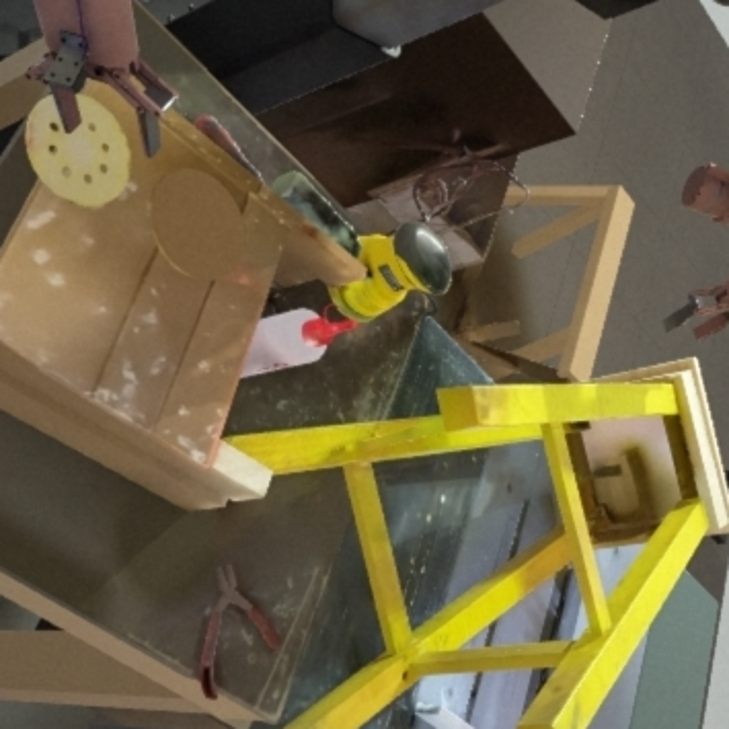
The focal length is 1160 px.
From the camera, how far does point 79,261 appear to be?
1.176m

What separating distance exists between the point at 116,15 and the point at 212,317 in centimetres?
37.0

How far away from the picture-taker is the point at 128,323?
1.206 metres

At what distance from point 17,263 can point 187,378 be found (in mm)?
215

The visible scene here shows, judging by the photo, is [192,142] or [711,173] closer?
[192,142]

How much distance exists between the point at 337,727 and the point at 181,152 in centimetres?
70.1

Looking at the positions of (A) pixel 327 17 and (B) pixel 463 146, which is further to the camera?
(B) pixel 463 146

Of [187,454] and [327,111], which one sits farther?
[327,111]

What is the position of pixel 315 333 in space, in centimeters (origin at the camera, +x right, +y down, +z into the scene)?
(-5.3, -3.4, 128.3)

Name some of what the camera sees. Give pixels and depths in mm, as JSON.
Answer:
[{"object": "trestle", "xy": [602, 274], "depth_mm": 2871}, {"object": "yellow sanding disc", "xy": [70, 155], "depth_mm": 1182}, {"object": "red-handled pliers", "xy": [270, 627], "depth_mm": 1419}, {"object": "white glue bottle", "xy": [270, 333], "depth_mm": 1309}, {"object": "brown wooden crate", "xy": [50, 315], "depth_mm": 1144}, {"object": "yellow wooden stool", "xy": [623, 485], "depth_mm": 1865}]

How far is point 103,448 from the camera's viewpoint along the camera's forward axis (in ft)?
4.115

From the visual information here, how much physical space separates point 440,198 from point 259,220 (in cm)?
129.7

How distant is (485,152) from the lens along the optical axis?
2403mm

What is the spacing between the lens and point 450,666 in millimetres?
1480

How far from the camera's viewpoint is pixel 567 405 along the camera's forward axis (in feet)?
4.504

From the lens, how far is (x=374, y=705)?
57.80 inches

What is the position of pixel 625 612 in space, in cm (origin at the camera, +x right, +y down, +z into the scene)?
(31.5, 30.0, 139.7)

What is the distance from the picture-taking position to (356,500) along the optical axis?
5.008ft
